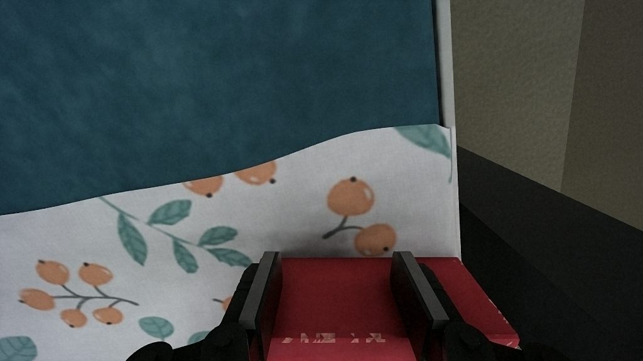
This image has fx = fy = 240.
From the viewpoint of this photo, point (483, 304) is 11 centimetres away.
The direct distance between point (107, 125) and point (176, 272) works out to 9 centimetres.
Point (613, 175) appears at a camera distance of 88 centimetres.
